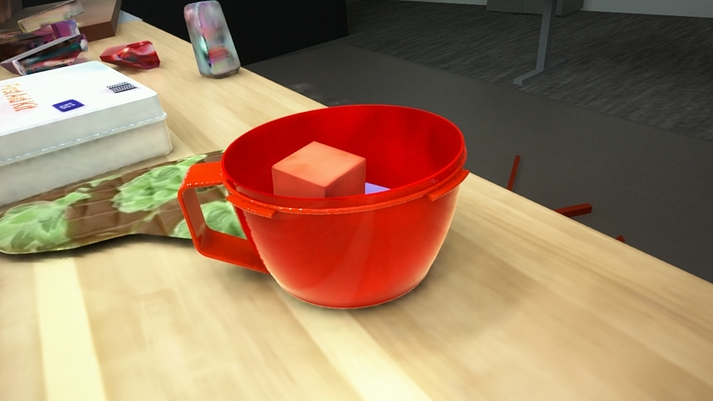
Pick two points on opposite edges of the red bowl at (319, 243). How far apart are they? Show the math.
Real size ≈ 13.7 cm
Edge pixels: (223, 154), (445, 235)
Size in pixels = √((445 − 223)² + (235 − 154)²) = 236 px
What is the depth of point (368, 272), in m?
0.259
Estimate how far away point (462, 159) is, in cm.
26.3
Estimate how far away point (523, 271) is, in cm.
30.3
